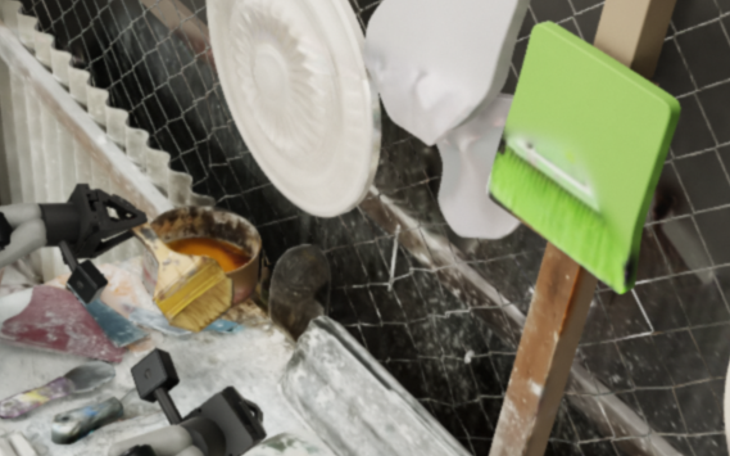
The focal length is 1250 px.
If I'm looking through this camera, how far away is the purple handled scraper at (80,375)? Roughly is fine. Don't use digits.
Six feet
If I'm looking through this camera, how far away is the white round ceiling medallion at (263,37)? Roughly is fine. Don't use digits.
Six feet
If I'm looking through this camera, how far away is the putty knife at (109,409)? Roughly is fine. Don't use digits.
Six feet
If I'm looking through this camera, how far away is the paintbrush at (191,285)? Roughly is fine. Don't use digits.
Five feet
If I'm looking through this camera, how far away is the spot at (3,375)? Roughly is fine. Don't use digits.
Six feet
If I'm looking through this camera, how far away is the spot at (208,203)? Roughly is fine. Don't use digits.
Seven feet
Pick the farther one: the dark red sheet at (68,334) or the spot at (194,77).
The spot at (194,77)
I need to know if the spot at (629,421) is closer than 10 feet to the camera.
Yep
